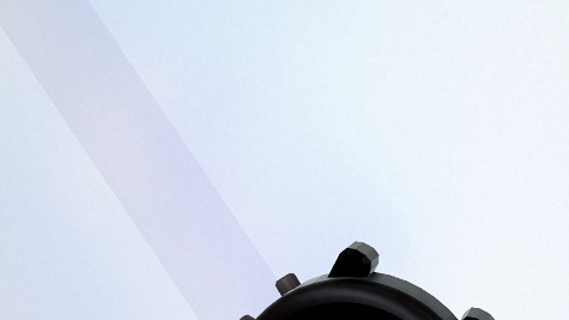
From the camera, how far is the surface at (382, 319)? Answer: 0.167 m.
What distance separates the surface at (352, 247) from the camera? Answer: 0.174 m.
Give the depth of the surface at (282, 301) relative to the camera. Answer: 0.173 m.
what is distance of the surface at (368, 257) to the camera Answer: 0.173 m.
